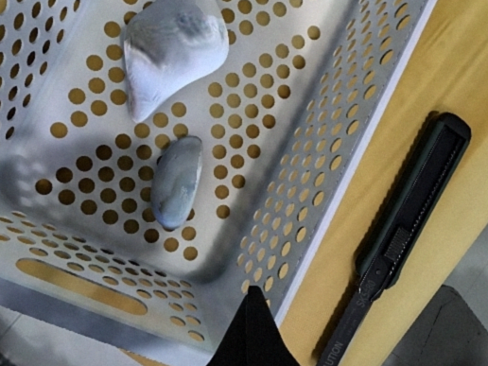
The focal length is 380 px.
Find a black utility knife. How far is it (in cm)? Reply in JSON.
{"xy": [447, 130], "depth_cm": 28.9}
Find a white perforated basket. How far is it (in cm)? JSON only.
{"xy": [45, 154], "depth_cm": 22.8}
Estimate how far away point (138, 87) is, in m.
0.221
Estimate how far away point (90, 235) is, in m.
0.237
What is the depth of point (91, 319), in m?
0.160
